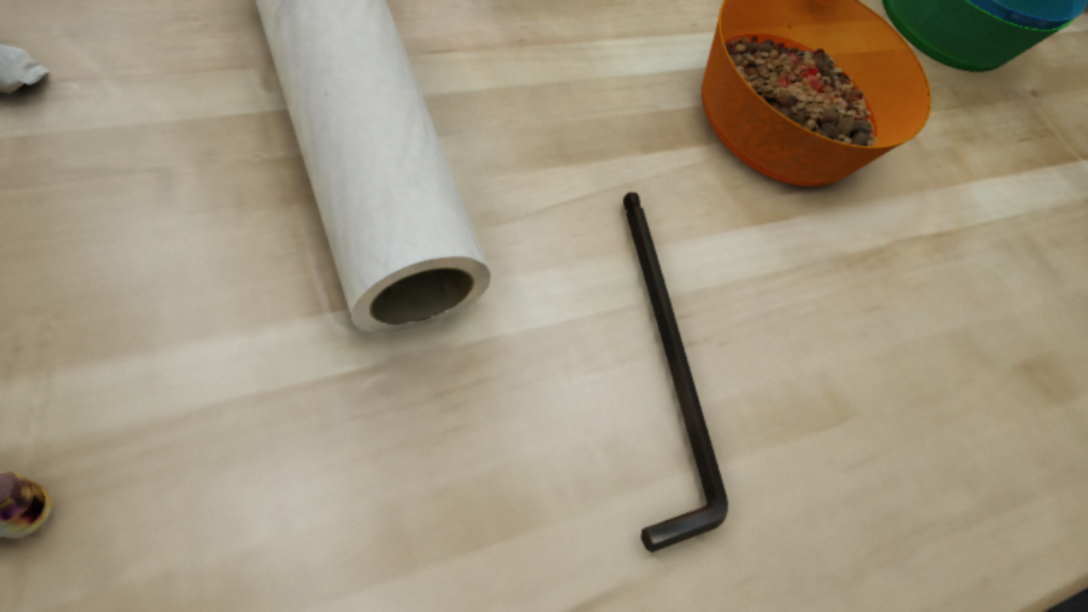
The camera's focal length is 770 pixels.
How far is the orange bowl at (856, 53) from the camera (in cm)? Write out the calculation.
Actual size ≈ 12.0 cm
Edge pixels: (701, 93), (930, 93)
Size in the image = 930 - 701 = 229 px
Depth = focal length · actual size / size in the image = 770 · 12.0 / 229 = 40.3 cm
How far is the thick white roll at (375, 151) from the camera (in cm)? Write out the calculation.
Actual size ≈ 5.3 cm
Edge pixels: (307, 172), (436, 133)
Size in the image = √((436 - 307)² + (172 - 133)²) = 135 px
Depth = focal length · actual size / size in the image = 770 · 5.3 / 135 = 30.2 cm
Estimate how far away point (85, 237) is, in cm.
29.2
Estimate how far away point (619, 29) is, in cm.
43.1
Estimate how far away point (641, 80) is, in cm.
41.6
